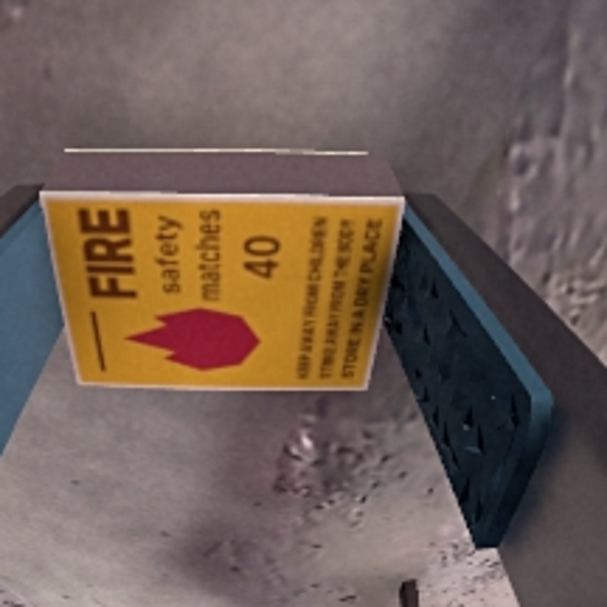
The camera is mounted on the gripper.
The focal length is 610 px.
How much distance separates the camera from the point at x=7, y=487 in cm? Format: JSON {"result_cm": 17.5}
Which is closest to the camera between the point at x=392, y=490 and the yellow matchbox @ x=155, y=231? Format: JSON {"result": "yellow matchbox @ x=155, y=231"}
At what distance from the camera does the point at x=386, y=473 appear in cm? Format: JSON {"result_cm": 18.1}
